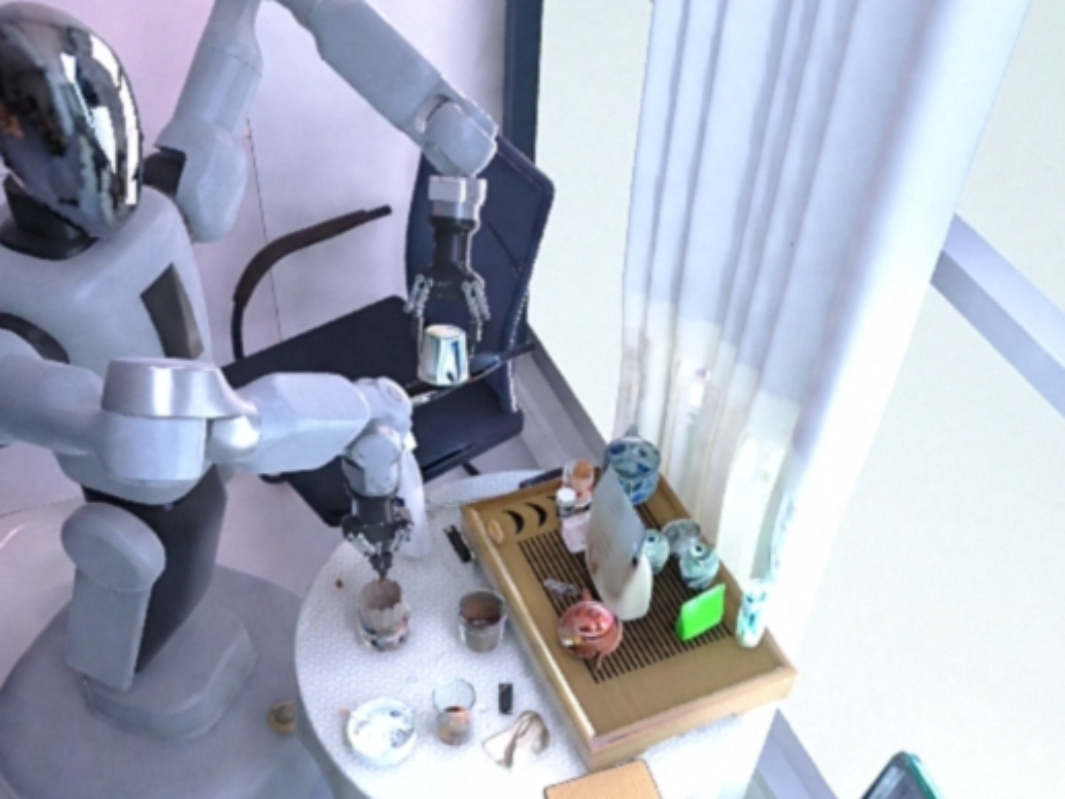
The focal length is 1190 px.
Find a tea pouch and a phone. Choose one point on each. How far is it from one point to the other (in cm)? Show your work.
Tea pouch: at (621, 579), depth ~ 166.4 cm
Phone: at (577, 795), depth ~ 159.8 cm
Gap across the image ~ 29.3 cm
Depth gap = 166.4 - 159.8 = 6.6 cm
Straight-line distance = sqrt(gap across the image**2 + depth gap**2) = sqrt(29.3**2 + 6.6**2) = 30.0 cm
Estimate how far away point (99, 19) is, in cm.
200.6
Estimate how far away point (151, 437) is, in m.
1.058
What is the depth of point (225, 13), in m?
1.573
